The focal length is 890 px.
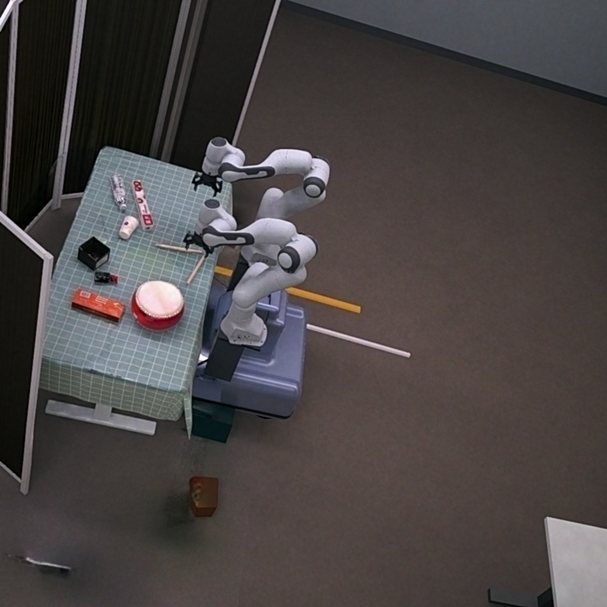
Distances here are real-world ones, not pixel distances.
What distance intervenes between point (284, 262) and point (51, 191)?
2.088 metres

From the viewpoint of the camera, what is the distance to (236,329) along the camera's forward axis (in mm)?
4147

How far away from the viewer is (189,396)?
13.260 feet

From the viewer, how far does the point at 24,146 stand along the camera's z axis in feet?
14.707

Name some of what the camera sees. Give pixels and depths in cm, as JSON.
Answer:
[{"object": "orange box", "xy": [98, 305], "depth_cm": 405.8}, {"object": "orange-brown block", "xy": [204, 501], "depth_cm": 439.2}, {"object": "black open box", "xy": [92, 245], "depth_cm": 428.5}, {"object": "dark teal box", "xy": [208, 420], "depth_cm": 460.1}, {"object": "red drum", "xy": [146, 306], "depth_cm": 402.1}]

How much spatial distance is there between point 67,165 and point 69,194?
0.249 m

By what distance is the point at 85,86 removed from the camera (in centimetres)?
470.2

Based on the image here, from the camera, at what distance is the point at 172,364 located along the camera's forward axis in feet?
13.226

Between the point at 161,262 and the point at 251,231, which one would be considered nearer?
the point at 251,231

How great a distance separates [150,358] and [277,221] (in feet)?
2.839

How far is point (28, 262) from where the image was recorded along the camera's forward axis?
302.4 centimetres

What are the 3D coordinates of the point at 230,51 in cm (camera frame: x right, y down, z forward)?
(-40.0, -138.9, 490.4)

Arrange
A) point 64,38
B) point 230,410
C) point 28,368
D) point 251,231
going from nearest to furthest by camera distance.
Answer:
point 28,368, point 251,231, point 64,38, point 230,410

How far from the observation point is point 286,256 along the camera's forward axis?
12.114 ft

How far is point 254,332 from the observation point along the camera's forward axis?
4.174m

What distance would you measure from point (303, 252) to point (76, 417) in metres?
1.605

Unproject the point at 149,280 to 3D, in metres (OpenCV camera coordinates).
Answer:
(-0.743, -0.110, 4.282)

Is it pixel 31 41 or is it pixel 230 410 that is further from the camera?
pixel 230 410
